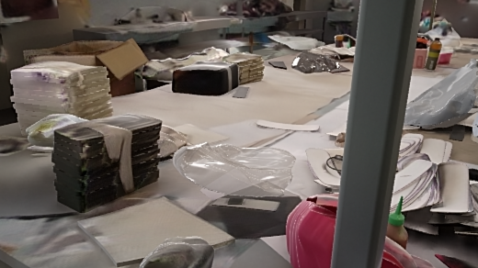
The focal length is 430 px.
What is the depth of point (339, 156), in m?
1.298
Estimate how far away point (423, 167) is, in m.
1.086
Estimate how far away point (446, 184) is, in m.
1.042
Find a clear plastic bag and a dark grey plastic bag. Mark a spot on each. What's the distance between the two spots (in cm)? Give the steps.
Clear plastic bag: at (239, 179), depth ≈ 111.3 cm
Dark grey plastic bag: at (324, 62), depth ≈ 284.2 cm
Offset in the image plane ≈ 85.4 cm
Depth offset = 284.2 - 111.3 = 172.9 cm
Distance = sqrt(offset in the image plane^2 + depth offset^2) = sqrt(85.4^2 + 172.9^2) = 192.8 cm
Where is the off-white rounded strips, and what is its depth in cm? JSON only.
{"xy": [458, 194], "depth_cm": 99.3}
